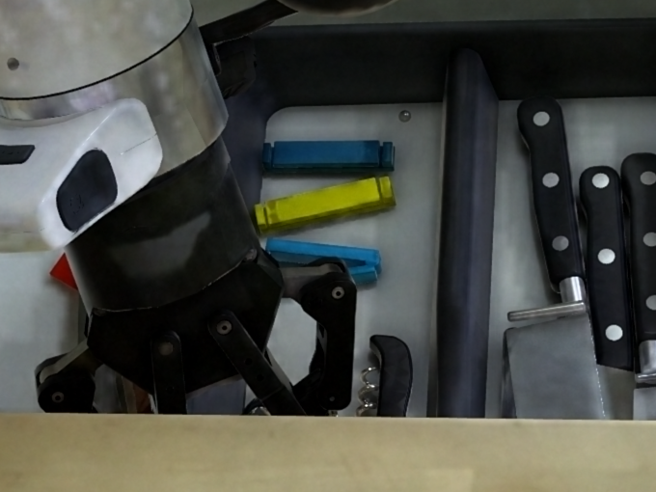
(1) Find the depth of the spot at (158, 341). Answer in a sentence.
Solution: The z-distance from the camera to the spot at (158, 341) is 1.25 m.
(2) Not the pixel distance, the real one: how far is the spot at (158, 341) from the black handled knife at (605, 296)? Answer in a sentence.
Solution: From the spot at (158, 341) to the black handled knife at (605, 296) it is 0.24 m.
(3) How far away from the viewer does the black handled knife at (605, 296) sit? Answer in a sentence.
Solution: The photo places the black handled knife at (605, 296) at a depth of 1.40 m.
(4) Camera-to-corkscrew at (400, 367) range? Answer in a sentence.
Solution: The distance from the camera to the corkscrew at (400, 367) comes out to 1.40 m.
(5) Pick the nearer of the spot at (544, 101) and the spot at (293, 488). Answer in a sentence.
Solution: When the spot at (544, 101) and the spot at (293, 488) are compared by distance to the camera, the closer is the spot at (293, 488).
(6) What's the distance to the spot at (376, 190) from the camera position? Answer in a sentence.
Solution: The spot at (376, 190) has a depth from the camera of 1.44 m.
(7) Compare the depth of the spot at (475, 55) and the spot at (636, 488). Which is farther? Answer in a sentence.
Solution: Comparing how far the spot at (475, 55) and the spot at (636, 488) are from the camera, the farther is the spot at (475, 55).
